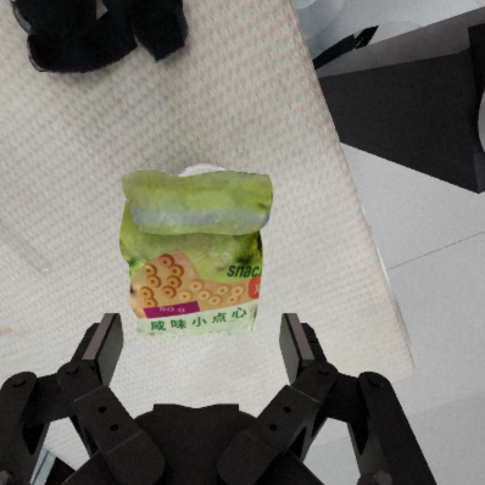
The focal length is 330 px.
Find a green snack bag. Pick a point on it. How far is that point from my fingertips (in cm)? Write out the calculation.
Where the fingertips would meet: at (201, 320), depth ~ 18.3 cm
Green snack bag: at (184, 293), depth ~ 21.3 cm
Forward = object depth - fingertip depth = 21.3 - 18.3 = 3.0 cm
Right of the fingertips ~ -1.2 cm
Down from the fingertips ~ -1.4 cm
Total distance = sqrt(forward**2 + right**2 + down**2) = sqrt(3.0**2 + (-1.2)**2 + (-1.4)**2) = 3.5 cm
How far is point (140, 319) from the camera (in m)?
0.231
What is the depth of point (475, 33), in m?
0.277
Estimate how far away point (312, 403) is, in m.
0.112
